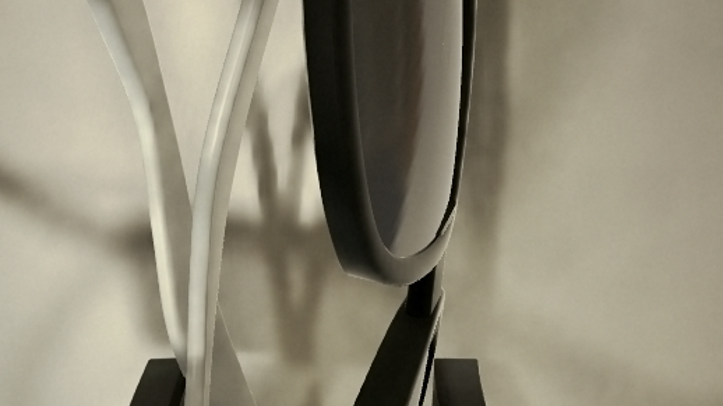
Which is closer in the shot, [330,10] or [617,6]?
[330,10]

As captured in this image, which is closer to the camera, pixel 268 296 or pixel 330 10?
pixel 330 10

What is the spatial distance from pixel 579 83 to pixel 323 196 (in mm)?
83

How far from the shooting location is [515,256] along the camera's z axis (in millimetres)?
177

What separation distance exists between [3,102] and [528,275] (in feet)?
0.324

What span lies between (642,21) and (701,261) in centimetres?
4.9

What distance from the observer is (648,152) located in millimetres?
167

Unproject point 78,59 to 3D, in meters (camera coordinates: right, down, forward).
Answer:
(-0.047, -0.024, 0.160)

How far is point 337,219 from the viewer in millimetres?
92

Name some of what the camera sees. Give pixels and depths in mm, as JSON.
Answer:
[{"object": "sunglasses", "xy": [380, 10], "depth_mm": 90}]

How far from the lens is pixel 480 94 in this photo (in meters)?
0.162

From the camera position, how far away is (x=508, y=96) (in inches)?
6.38

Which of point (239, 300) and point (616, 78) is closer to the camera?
point (616, 78)

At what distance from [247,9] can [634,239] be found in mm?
92

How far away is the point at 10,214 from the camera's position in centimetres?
17.4

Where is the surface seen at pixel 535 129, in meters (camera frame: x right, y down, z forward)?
(0.030, -0.013, 0.165)

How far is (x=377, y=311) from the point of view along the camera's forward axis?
183 mm

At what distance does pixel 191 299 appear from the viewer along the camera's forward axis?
5.20 inches
